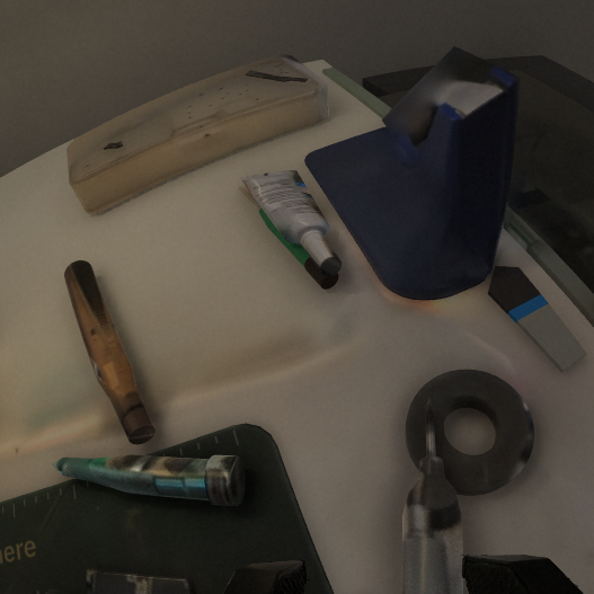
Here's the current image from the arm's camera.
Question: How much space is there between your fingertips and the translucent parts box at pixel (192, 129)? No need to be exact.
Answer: about 27 cm

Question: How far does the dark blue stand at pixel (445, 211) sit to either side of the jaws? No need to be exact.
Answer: right by 4 cm

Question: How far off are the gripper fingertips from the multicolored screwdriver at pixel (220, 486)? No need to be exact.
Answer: about 7 cm

